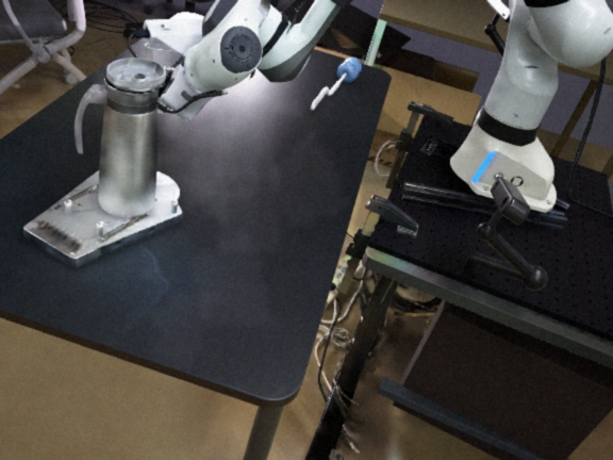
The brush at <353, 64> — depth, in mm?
1698
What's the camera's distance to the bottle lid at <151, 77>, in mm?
927
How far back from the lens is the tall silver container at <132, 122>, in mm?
910
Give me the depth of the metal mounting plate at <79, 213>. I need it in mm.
998
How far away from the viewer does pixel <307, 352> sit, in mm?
900
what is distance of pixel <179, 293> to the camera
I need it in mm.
937
